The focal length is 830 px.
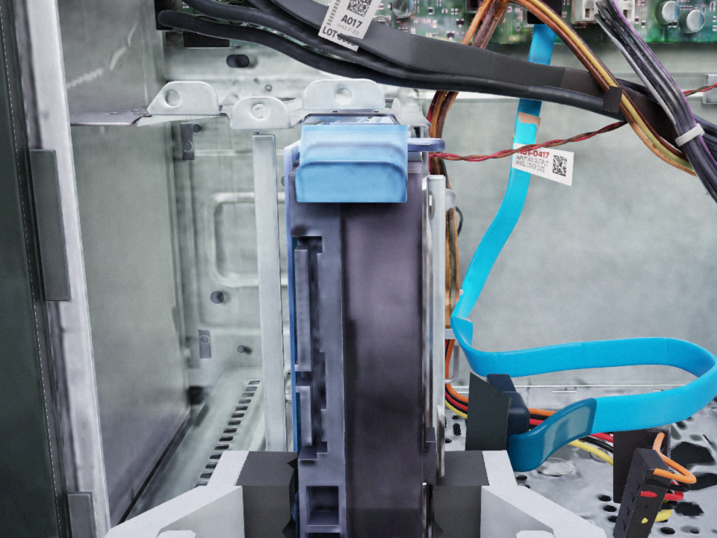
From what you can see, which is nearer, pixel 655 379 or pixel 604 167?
pixel 604 167

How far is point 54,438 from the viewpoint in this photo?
7.18 inches

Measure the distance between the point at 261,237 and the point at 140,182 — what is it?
124 mm

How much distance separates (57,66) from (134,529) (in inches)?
3.63

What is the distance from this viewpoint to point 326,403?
0.140 meters

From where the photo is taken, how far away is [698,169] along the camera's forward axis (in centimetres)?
25.6

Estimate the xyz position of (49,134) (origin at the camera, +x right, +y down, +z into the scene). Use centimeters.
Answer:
(-6.2, -2.7, 17.1)

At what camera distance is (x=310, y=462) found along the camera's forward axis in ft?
0.467

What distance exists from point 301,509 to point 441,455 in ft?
0.085

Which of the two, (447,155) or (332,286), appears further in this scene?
(447,155)

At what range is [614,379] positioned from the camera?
349mm

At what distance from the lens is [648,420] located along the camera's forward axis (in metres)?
0.171

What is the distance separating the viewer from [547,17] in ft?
0.865

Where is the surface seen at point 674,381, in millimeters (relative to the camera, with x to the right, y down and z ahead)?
(135, 48, 348)

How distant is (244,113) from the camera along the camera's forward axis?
177 mm

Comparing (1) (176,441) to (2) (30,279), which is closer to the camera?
(2) (30,279)

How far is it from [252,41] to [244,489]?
163mm
